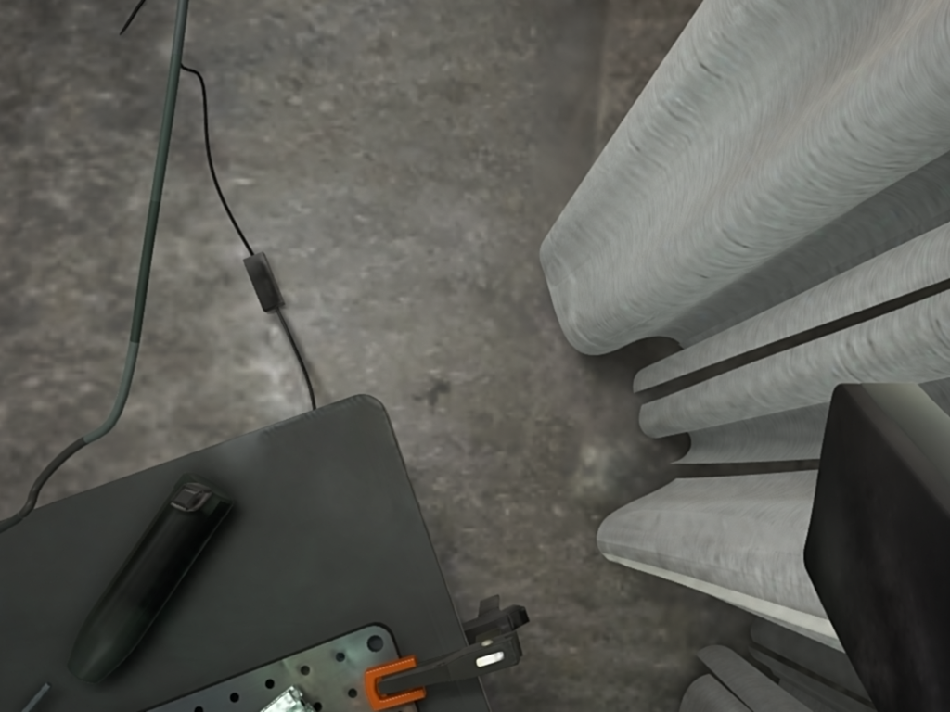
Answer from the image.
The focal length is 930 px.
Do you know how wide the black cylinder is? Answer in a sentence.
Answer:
The width across the black cylinder works out to 38 mm.
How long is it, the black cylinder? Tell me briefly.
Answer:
Along its longest axis, the black cylinder measures 156 mm.
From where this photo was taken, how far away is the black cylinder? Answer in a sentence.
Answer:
Judging by eye, the black cylinder is 615 mm from the camera.
